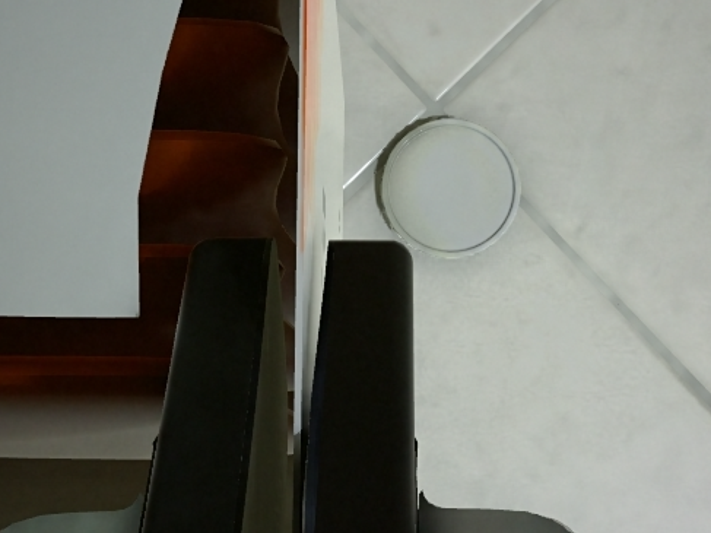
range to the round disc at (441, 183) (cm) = 27.2
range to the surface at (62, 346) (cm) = 14.5
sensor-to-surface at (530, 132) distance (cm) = 27.5
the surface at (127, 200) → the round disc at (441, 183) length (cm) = 16.9
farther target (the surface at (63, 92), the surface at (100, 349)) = surface at (100, 349)
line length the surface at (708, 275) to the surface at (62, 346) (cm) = 16.7
